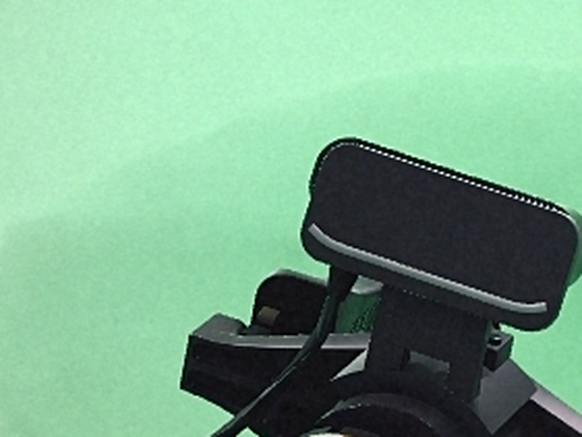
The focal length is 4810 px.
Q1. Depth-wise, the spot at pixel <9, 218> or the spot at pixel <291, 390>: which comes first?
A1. The spot at pixel <291, 390>.

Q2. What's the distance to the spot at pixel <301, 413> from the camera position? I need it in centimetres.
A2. 142 cm.

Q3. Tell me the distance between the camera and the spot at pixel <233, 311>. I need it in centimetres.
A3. 171 cm.

